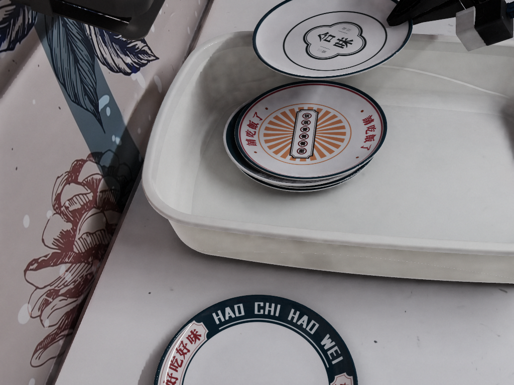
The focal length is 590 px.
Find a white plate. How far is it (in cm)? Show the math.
Pixel: (282, 144)
Opposite edges: (234, 130), (387, 130)
Apparent span = 387 - 234 = 153 px
Actual span ≈ 17.9 cm
Depth = focal length · actual span / apparent span = 590 · 17.9 / 153 = 69.0 cm
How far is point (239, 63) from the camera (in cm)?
77.2
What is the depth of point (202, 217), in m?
0.547
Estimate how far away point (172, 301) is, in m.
0.594
